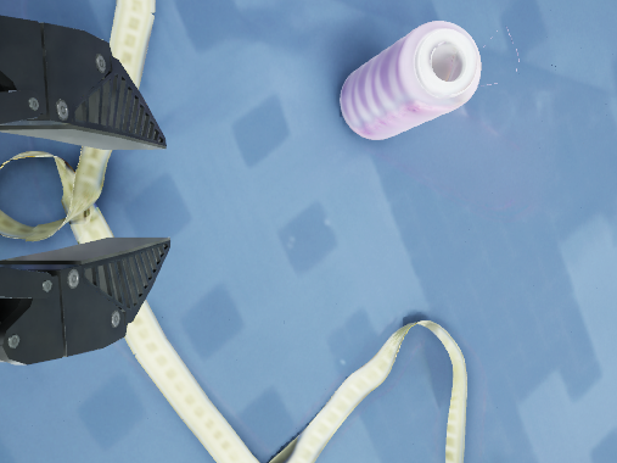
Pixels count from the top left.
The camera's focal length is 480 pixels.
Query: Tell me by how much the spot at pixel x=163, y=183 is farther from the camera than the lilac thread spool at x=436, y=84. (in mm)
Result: 83
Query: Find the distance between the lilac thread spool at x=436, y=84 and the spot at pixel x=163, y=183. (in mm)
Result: 170
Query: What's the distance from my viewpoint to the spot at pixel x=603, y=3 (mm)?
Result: 345
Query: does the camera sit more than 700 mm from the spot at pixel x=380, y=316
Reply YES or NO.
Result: NO.
